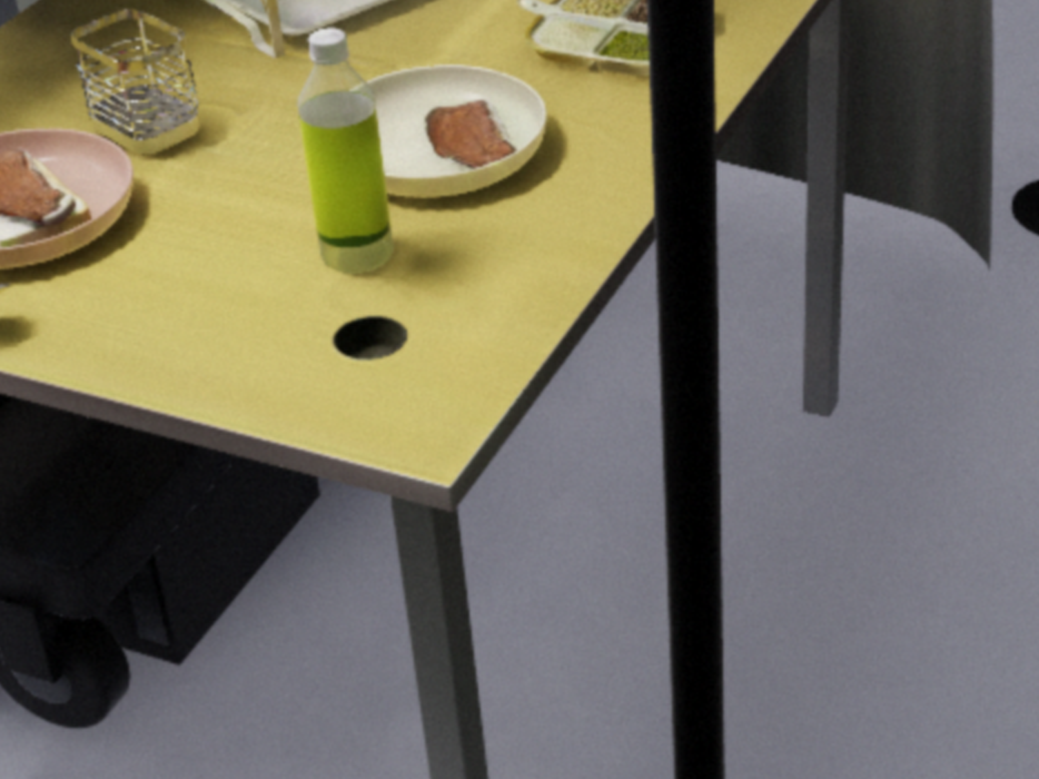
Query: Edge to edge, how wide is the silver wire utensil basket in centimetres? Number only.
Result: 11
